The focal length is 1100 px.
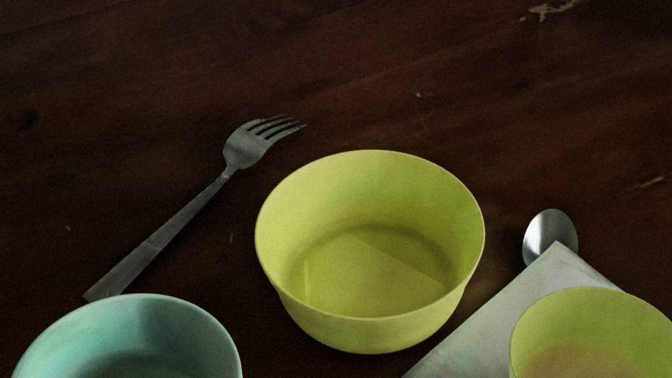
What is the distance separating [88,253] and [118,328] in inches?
8.05

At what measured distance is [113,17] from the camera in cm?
79.8

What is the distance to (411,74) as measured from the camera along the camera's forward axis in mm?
739

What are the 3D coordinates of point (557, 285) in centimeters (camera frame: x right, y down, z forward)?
(11.9, 5.2, 59.0)

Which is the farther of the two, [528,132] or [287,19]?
[287,19]

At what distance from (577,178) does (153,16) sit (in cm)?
33.0

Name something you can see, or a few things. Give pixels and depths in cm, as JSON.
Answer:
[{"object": "yellow bowl", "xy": [401, 278], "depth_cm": 61.0}, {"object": "silver fork", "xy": [244, 147], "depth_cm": 67.1}]

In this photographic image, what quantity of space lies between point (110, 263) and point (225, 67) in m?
0.18

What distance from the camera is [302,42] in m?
0.77

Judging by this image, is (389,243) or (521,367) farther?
(389,243)

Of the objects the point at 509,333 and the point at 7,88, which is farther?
the point at 7,88

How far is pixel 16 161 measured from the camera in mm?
695

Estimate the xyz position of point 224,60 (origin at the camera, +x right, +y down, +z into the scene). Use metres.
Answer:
(-0.076, -0.088, 0.757)

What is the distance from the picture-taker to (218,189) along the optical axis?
66.0 centimetres

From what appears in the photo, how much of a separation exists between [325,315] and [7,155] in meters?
0.27

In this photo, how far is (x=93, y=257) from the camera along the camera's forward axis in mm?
635

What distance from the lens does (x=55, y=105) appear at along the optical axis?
73.2cm

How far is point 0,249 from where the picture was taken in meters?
0.64
